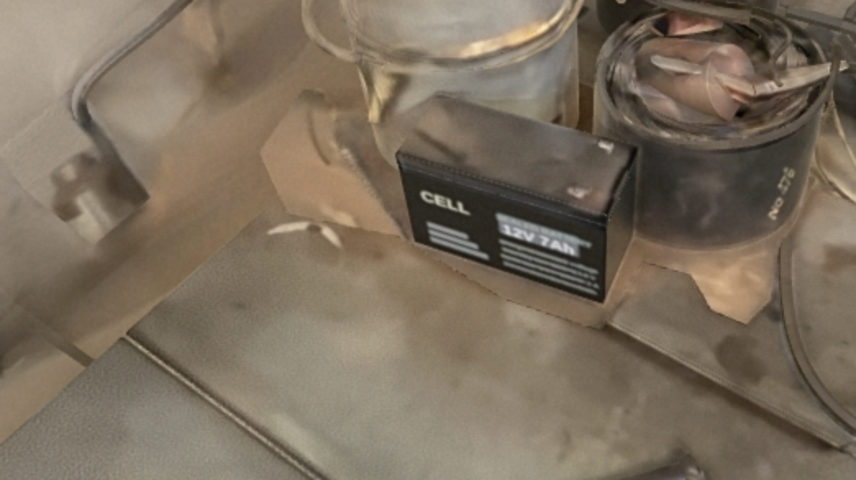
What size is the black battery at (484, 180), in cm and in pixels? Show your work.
Actual size ≈ 17.0 cm
Edges: (396, 151), (634, 229)
Apparent size = √((634 - 396)² + (229 - 151)²) = 250 px
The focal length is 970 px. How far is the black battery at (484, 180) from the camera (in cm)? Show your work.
Distance from the camera = focal length · actual size / apparent size = 970 · 17.0 / 250 = 66.0 cm
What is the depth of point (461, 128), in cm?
65.0
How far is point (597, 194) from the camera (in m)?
0.598
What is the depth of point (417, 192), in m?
0.657
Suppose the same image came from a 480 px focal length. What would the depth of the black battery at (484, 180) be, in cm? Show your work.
Distance from the camera = focal length · actual size / apparent size = 480 · 17.0 / 250 = 32.6 cm
